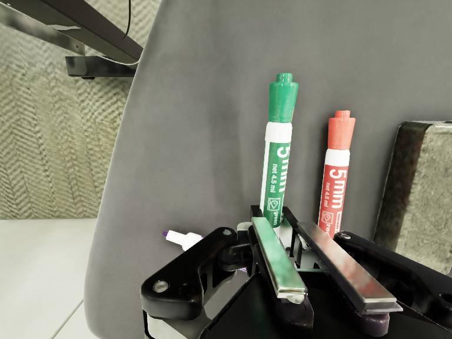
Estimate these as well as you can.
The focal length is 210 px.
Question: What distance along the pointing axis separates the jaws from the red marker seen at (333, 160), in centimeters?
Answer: about 0.5 cm

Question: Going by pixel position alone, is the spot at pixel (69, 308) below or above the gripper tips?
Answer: below

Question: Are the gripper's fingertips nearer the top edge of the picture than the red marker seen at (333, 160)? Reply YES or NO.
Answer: NO

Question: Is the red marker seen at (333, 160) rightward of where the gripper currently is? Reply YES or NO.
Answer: YES

